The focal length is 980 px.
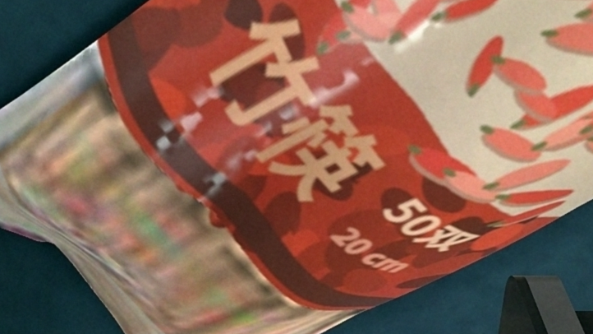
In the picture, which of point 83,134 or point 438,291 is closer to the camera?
point 83,134

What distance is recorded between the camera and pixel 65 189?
0.240 meters

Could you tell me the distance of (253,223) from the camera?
0.241 m

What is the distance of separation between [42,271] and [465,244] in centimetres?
12.3

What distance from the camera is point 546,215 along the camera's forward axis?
259mm

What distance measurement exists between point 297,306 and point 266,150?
0.051 metres

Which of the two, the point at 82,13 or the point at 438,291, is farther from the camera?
the point at 438,291

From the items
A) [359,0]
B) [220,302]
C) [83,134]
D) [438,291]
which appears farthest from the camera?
[438,291]

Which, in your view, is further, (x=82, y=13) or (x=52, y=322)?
(x=52, y=322)

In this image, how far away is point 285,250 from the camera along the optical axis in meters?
0.246

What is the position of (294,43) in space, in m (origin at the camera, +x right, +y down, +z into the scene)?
(0.000, -0.027, 0.218)

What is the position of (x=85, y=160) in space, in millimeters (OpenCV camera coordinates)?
(-51, -2, 235)

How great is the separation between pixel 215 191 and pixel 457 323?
10.2 cm

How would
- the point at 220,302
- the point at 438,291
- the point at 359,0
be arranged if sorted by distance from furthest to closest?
the point at 438,291 > the point at 220,302 > the point at 359,0

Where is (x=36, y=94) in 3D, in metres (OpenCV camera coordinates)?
(-0.065, -0.018, 0.243)

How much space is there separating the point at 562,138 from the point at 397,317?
0.296ft

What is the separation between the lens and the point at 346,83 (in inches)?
8.68

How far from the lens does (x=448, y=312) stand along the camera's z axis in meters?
0.297

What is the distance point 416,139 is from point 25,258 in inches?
4.94

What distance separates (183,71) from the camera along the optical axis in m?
0.226

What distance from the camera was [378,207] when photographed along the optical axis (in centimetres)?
23.9

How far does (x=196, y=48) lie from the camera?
0.225 meters

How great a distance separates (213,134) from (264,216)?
0.026 m
